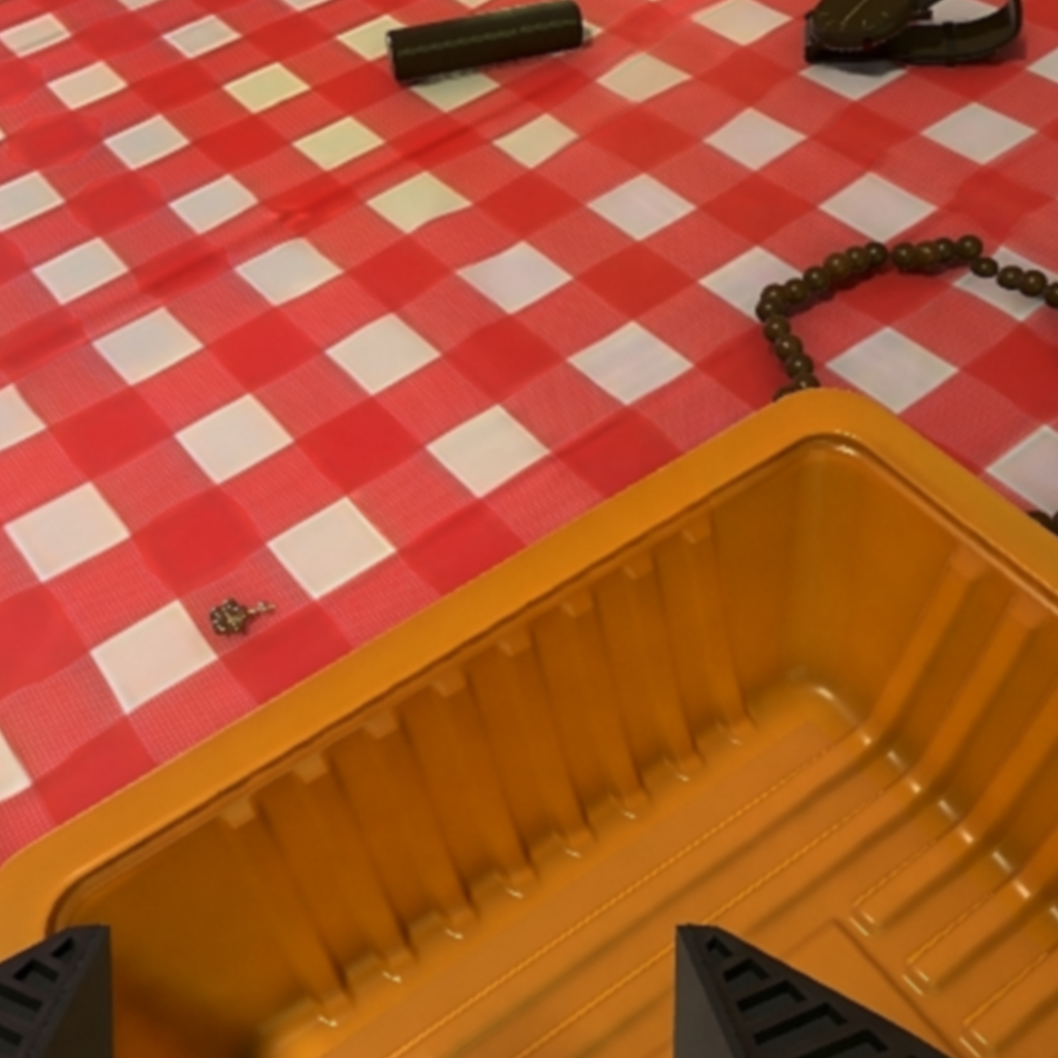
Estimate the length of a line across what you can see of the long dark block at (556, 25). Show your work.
Actual size: about 2.5 cm
Edge pixels: (518, 33), (582, 21)
Size in pixels = sqrt((582 - 518)^2 + (33 - 21)^2) = 65 px
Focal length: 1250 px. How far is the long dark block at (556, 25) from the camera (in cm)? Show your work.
Distance from the camera = focal length * actual size / size in pixels = 1250 * 2.5 / 65 = 48.1 cm
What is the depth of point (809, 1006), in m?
0.115
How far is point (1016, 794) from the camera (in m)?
0.245
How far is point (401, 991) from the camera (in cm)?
25.0
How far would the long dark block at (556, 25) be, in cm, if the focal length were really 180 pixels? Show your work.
Distance from the camera = focal length * actual size / size in pixels = 180 * 2.5 / 65 = 6.9 cm
